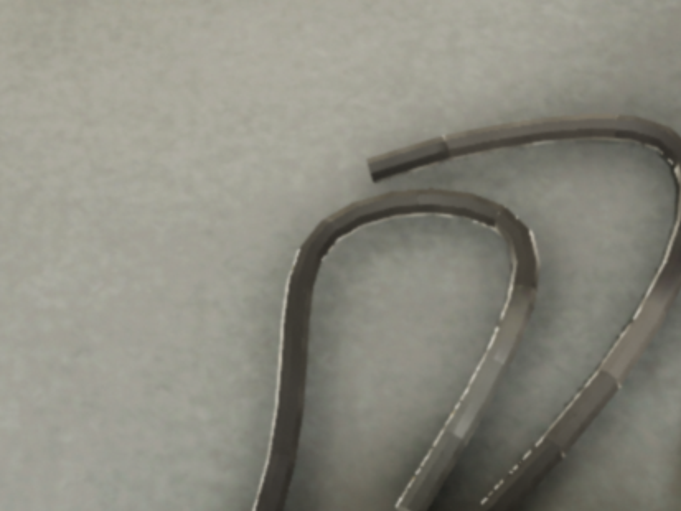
### Between the cables near (x=587, y=409) and the spot at (x=142, y=84), which is at greater depth?
The spot at (x=142, y=84)

### Please compute the straight-line distance between the cables near (x=587, y=409) and the spot at (x=568, y=346).
1.5 cm

### Length of the straight line joining the spot at (x=452, y=287) and the spot at (x=244, y=182)?
4.5 cm

### Measured from the camera, is the spot at (x=42, y=42) farther than the spot at (x=89, y=487)?
Yes

